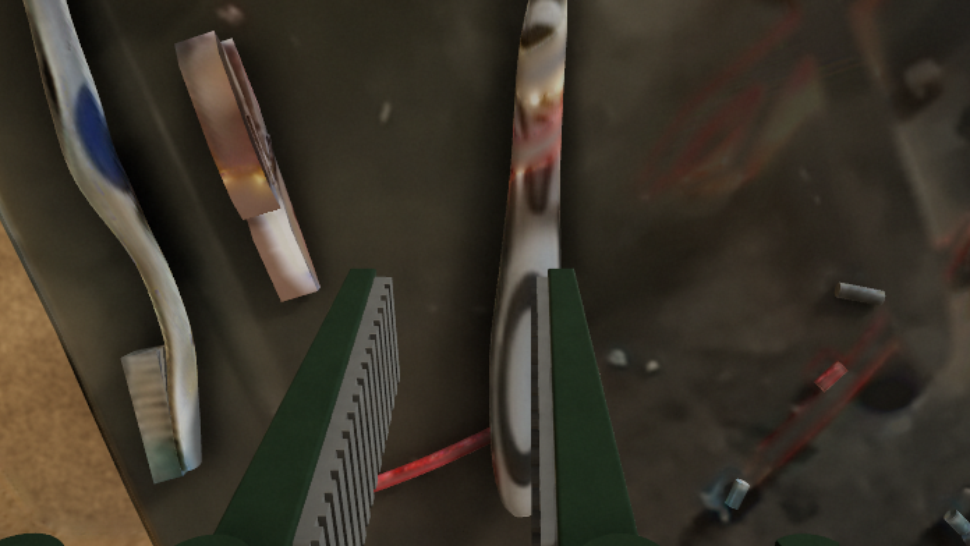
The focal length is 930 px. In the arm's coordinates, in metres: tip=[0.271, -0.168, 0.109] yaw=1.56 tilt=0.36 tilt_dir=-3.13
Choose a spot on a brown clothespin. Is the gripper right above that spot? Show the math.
Brown clothespin: pixel (247, 165)
Where the gripper would land: (480, 291)
Gap right in the picture ≈ -0.049 m
Gap up in the picture ≈ 0.030 m
Picture right, in the arm's axes = (cos(yaw), sin(yaw)) = (cos(1.56), sin(1.56)) = (0.011, 1.000)
Picture up, in the arm's axes = (-sin(yaw), cos(yaw)) = (-1.000, 0.011)
Move = gap right * picture right + gap up * picture up = -0.049 * (0.011, 1.000) + 0.030 * (-1.000, 0.011) = (-0.031, -0.049) m
New position = tip + move = (0.271, -0.168) + (-0.031, -0.049) = (0.240, -0.217) m
Distance to move = sqrt((-0.031)^2 + (-0.049)^2) = 0.058 m
Lined up (within 0.02 m)? 0.058 >= 0.02, so no
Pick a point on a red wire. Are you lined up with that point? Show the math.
Red wire: pixel (409, 468)
Where the gripper would land: (480, 291)
Gap right in the picture ≈ -0.018 m
Gap up in the picture ≈ -0.042 m
Picture right, in the arm's axes = (cos(yaw), sin(yaw)) = (cos(1.56), sin(1.56)) = (0.011, 1.000)
Picture up, in the arm's axes = (-sin(yaw), cos(yaw)) = (-1.000, 0.011)
Move = gap right * picture right + gap up * picture up = -0.018 * (0.011, 1.000) + (-0.042) * (-1.000, 0.011) = (0.042, -0.018) m
New position = tip + move = (0.271, -0.168) + (0.042, -0.018) = (0.313, -0.186) m
Distance to move = sqrt(0.042^2 + (-0.018)^2) = 0.046 m
Lined up (within 0.02 m)? 0.046 >= 0.02, so no
